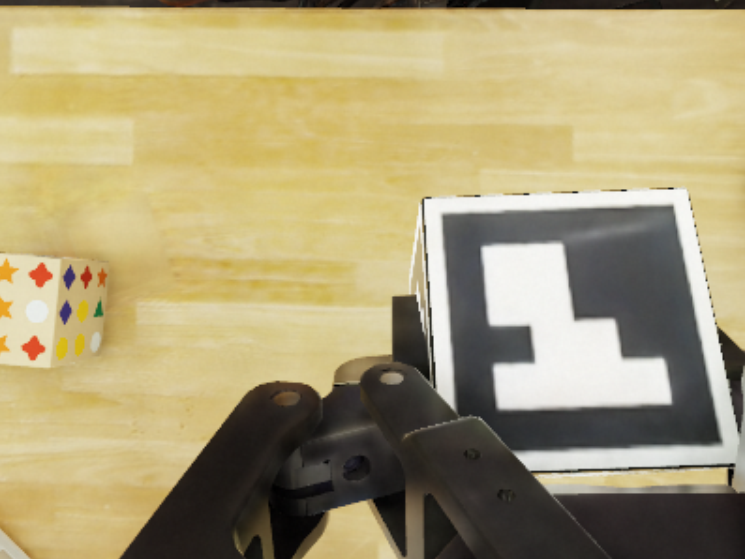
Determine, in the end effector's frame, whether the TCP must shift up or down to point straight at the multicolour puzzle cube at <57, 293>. Down.
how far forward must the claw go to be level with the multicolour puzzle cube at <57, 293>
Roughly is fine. 15 cm.
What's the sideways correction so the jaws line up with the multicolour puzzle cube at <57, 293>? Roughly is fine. Left by 21 cm.
